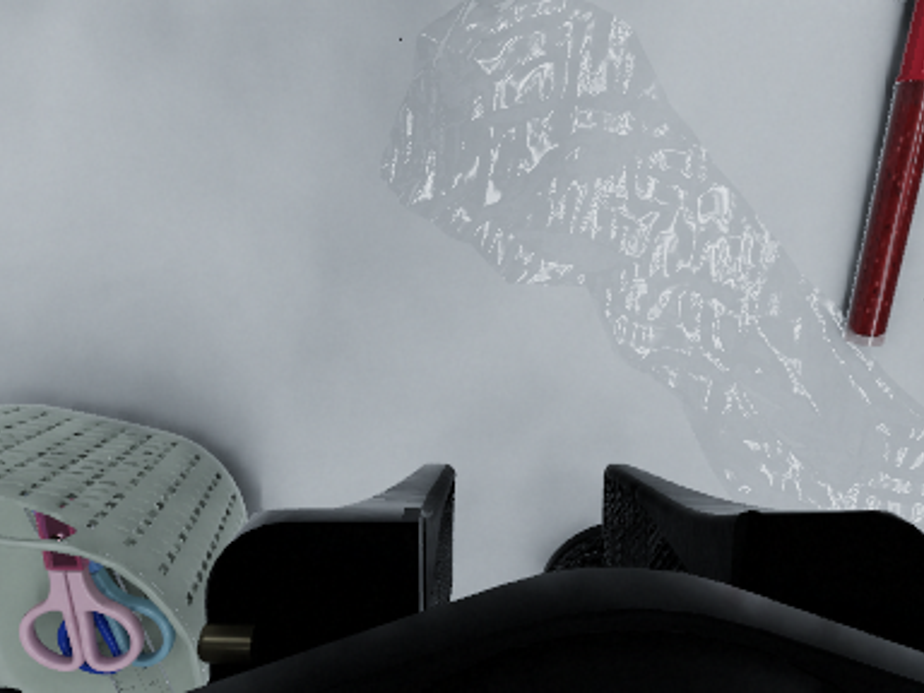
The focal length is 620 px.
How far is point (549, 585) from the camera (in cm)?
5.2
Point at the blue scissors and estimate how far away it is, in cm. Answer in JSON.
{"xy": [157, 614], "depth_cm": 29.5}
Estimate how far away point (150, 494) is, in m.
0.216
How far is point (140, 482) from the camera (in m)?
0.221
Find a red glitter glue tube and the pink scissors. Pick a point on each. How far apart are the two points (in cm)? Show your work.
Red glitter glue tube: pixel (877, 299), depth ≈ 23.6 cm
Pink scissors: pixel (75, 588), depth ≈ 28.2 cm
Gap in the image plane ≈ 36.1 cm
Depth gap = 28.2 - 23.6 = 4.6 cm
Distance = sqrt(gap in the image plane^2 + depth gap^2) = sqrt(36.1^2 + 4.6^2) = 36.4 cm
